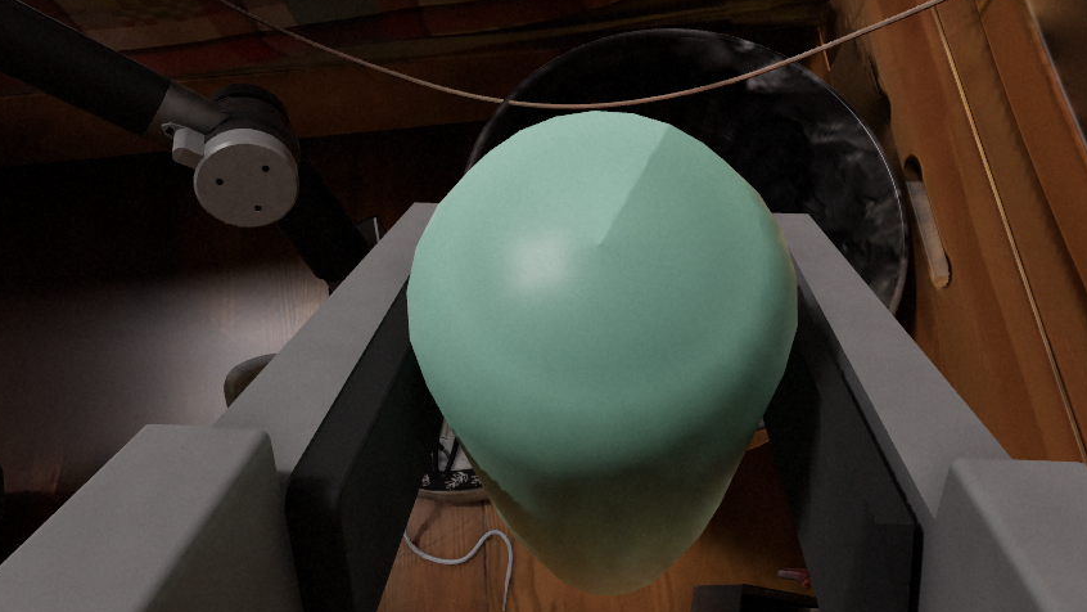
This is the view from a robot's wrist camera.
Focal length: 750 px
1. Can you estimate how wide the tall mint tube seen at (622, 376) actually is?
That'd be about 27 mm.
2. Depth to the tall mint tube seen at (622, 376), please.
The tall mint tube seen at (622, 376) sits about 41 mm away.
